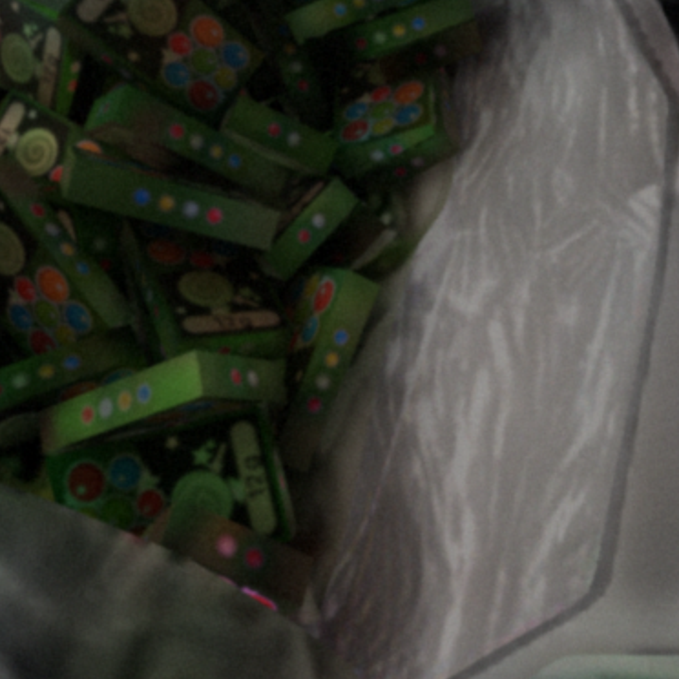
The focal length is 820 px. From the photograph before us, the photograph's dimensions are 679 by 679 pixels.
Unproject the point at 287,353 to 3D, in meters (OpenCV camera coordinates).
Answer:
(-0.020, 0.005, 0.323)

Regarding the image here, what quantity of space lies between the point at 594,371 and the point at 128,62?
22.5 centimetres

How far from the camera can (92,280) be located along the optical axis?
12.10 inches

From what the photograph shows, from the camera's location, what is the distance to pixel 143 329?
315 millimetres

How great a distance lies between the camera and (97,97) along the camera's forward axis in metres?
0.353

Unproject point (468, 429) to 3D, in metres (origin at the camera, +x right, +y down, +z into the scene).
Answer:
(0.043, 0.030, 0.275)

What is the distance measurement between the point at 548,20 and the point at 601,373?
176mm

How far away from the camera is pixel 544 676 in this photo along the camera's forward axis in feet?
0.677

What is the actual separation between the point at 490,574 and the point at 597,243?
0.115m

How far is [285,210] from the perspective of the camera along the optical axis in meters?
0.347

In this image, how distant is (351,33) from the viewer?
35.6 centimetres

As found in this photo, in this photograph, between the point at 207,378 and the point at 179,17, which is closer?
the point at 207,378

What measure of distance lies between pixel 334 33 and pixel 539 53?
0.090 meters

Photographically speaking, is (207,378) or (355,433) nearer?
(207,378)

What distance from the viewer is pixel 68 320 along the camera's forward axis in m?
0.310

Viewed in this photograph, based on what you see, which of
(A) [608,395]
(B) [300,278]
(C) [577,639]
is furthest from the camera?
(B) [300,278]

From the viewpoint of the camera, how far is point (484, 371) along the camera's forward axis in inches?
11.03
